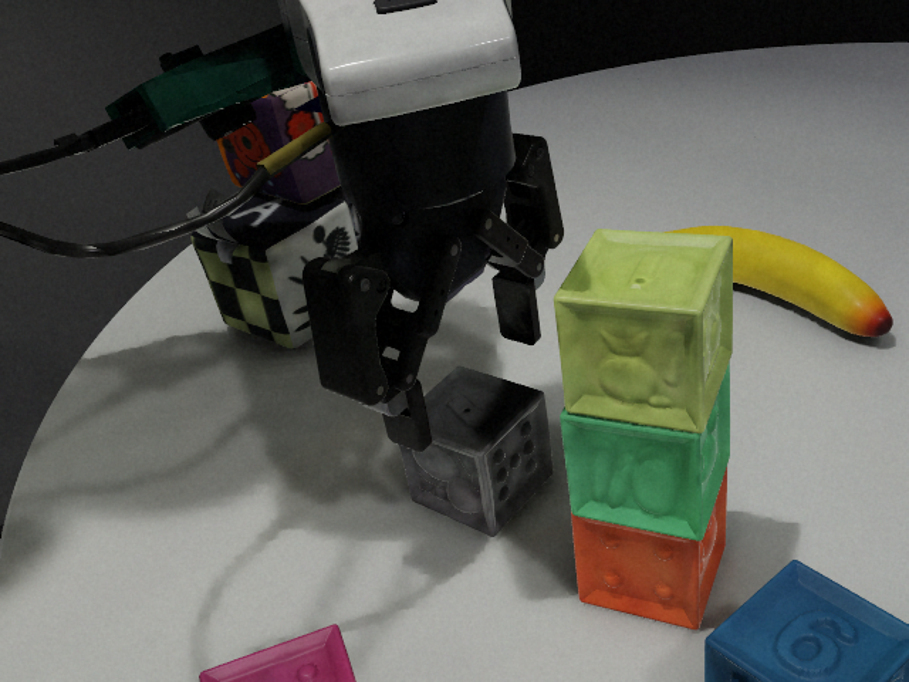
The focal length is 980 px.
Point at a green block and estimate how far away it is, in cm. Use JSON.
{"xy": [649, 465], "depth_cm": 37.2}
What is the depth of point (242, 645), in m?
0.442
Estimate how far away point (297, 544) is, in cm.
49.1
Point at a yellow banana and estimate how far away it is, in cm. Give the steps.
Location: (763, 260)
Endpoints: (770, 293), (793, 240)
Span in pixels = √((793 − 770)² + (293 − 240)²) = 58 px
Actual span ≈ 3.5 cm
Distance from the camera = focal length × actual span ÷ span in pixels = 980 × 3.5 ÷ 58 = 59.1 cm
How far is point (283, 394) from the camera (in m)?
0.602
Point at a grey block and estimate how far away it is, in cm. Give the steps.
Location: (490, 449)
Endpoints: (450, 516), (511, 382)
Span in pixels = √((511 − 450)² + (516 − 382)²) = 147 px
Actual span ≈ 7.4 cm
Distance from the camera = focal length × actual span ÷ span in pixels = 980 × 7.4 ÷ 147 = 49.3 cm
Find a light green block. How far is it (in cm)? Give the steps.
Location: (624, 333)
Endpoints: (638, 423), (648, 231)
Span in pixels = √((648 − 638)² + (423 − 231)²) = 192 px
Actual span ≈ 7.3 cm
Distance from the camera = focal length × actual span ÷ span in pixels = 980 × 7.3 ÷ 192 = 37.3 cm
